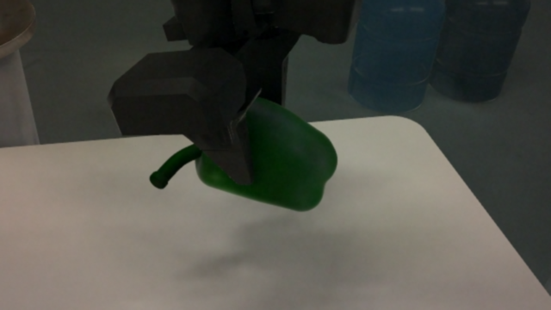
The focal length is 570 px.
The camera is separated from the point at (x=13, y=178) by 0.483 m.
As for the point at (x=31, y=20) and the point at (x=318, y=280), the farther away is the point at (x=31, y=20).
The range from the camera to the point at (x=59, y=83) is 2.021 m.
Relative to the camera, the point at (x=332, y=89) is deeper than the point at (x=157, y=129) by 1.838 m.
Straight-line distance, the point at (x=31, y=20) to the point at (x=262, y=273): 0.496 m.
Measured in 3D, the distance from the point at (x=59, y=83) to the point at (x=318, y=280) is 1.823 m.
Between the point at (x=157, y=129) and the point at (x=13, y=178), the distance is 0.264 m.
